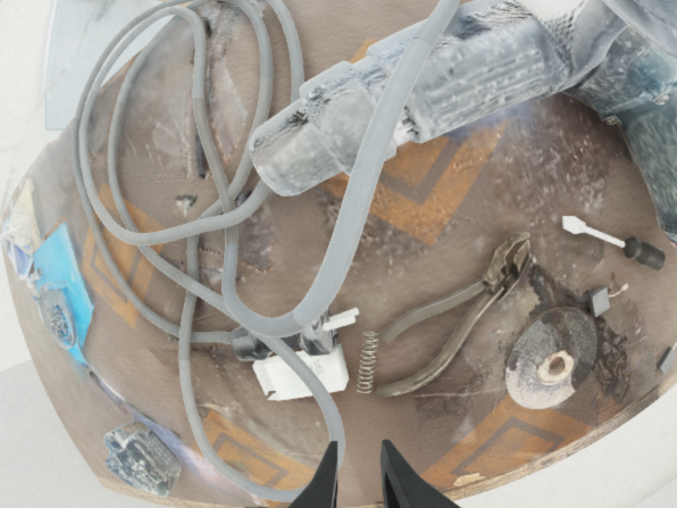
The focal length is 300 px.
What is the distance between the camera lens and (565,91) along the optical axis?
135 millimetres

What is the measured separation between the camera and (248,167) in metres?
0.19

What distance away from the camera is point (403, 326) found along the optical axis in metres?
0.18

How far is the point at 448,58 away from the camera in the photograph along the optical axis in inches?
4.20

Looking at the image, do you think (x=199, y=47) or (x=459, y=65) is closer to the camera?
(x=459, y=65)

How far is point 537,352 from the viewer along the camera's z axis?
0.17 meters

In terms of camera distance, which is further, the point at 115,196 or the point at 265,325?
the point at 115,196

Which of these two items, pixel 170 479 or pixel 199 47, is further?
pixel 170 479

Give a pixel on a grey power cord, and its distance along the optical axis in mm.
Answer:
(311, 329), 170 mm

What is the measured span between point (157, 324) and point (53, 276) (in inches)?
8.50

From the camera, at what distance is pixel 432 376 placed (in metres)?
0.18

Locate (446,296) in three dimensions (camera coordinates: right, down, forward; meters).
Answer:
(0.068, 0.026, 0.179)

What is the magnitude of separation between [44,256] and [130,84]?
0.26 metres

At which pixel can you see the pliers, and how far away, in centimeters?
(494, 280), 16.6 centimeters

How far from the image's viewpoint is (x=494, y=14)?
0.315 feet

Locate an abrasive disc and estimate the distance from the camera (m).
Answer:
[563,341], 0.164 m

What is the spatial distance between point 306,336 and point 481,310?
10.8 cm

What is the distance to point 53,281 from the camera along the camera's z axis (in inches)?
10.33

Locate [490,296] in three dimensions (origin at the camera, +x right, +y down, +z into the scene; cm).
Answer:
(9.3, 2.6, 16.7)

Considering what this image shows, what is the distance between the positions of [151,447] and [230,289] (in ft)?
0.78

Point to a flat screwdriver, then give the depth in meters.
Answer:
[645,258], 0.133 meters
